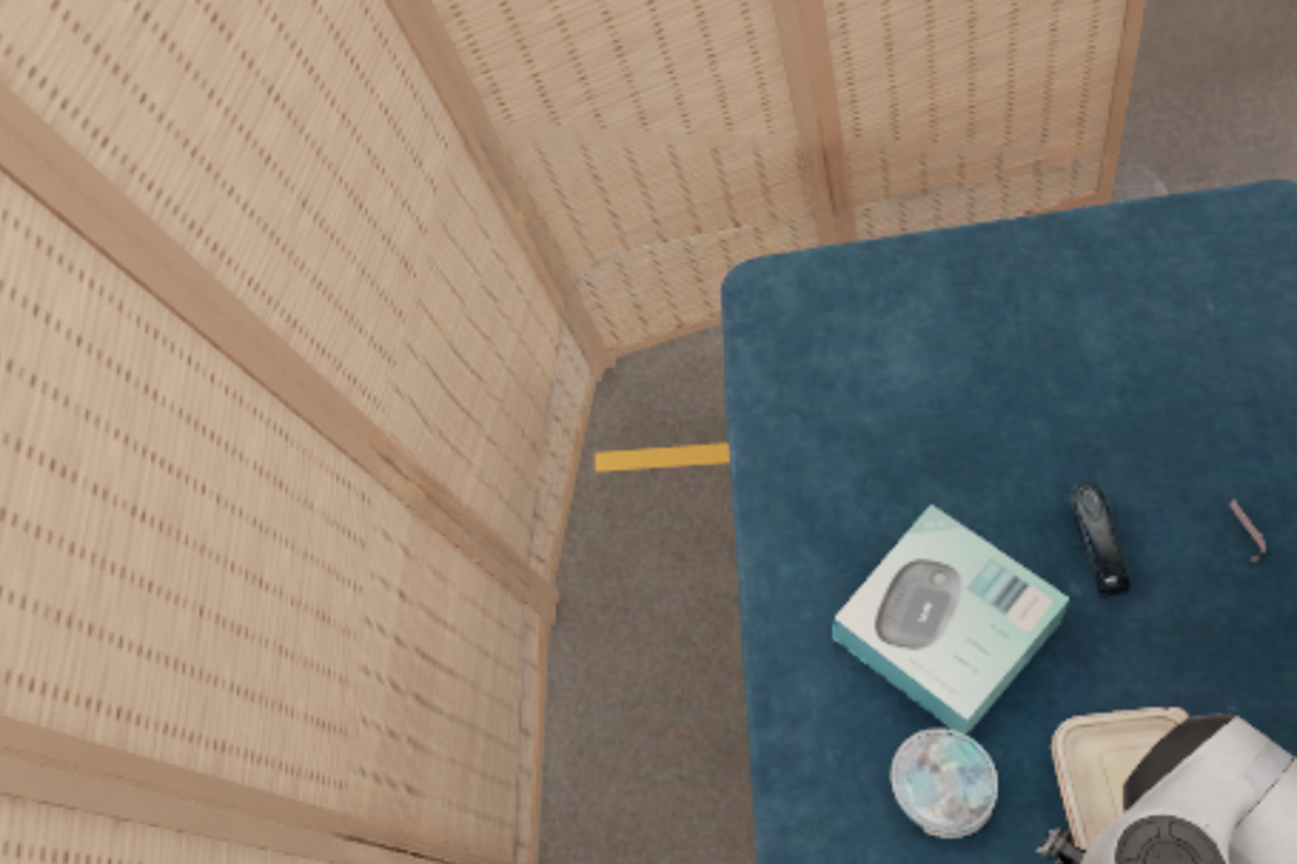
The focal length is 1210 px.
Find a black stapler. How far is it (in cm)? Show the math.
Location: (1110, 580)
Edge pixels: (1082, 482), (1115, 595)
Apparent size = sqrt((1115 - 1082)^2 + (595 - 482)^2) = 118 px
True size: about 12.2 cm
Depth = focal length * true size / apparent size = 1210 * 12.2 / 118 = 125.1 cm
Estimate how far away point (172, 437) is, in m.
1.20
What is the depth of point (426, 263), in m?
1.69
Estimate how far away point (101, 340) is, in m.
1.12
